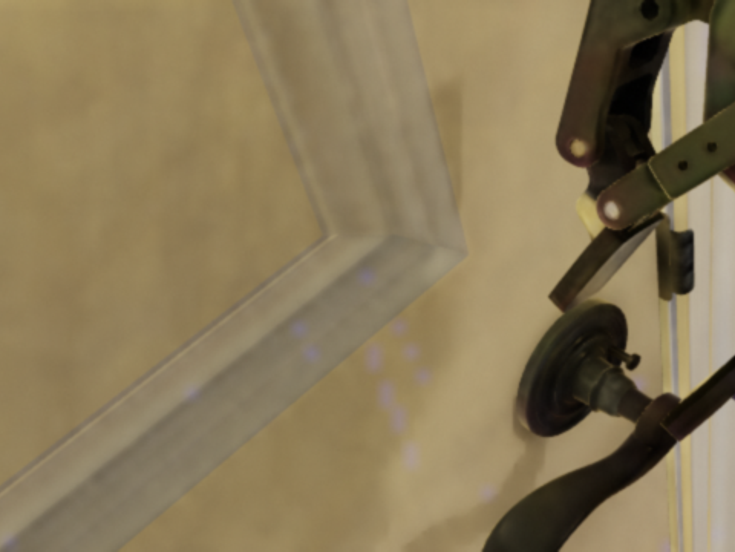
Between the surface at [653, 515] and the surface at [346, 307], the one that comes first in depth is the surface at [346, 307].
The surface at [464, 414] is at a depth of 37cm.
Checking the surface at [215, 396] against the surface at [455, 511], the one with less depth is the surface at [215, 396].
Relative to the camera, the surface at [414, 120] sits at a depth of 29cm.
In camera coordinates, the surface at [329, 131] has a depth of 27cm.
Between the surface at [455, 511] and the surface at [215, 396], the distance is 15cm.
